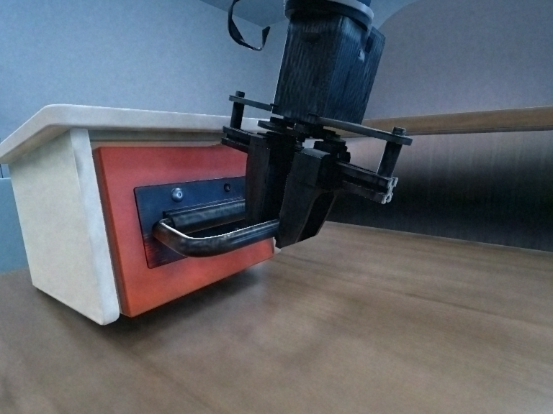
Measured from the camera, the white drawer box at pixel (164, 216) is 17.5cm away.
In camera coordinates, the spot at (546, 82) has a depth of 37.5cm.
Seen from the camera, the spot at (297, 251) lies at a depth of 31.3cm.
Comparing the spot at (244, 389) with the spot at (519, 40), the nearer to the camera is the spot at (244, 389).
